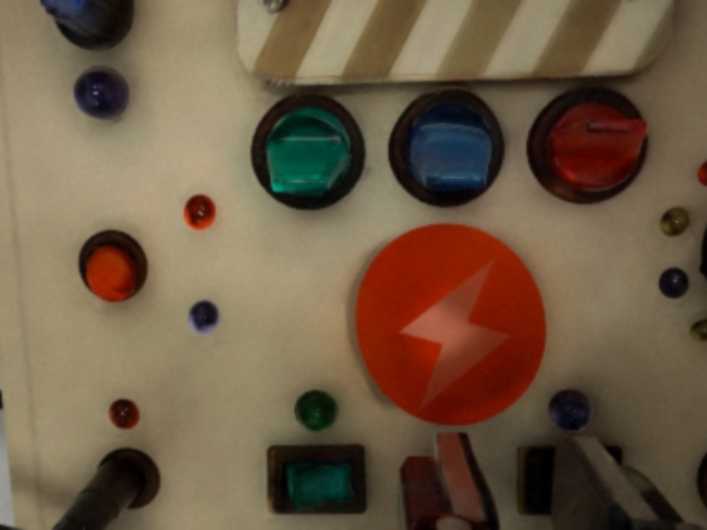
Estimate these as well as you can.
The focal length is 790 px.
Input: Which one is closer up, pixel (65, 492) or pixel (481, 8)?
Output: Pixel (481, 8).
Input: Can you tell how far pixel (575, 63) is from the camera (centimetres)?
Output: ~15 centimeters.
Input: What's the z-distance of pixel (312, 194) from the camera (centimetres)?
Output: ~16 centimeters.
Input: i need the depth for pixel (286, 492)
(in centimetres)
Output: ~17 centimeters.
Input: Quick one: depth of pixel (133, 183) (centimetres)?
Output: ~16 centimeters.
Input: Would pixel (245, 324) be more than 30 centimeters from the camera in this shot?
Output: No.
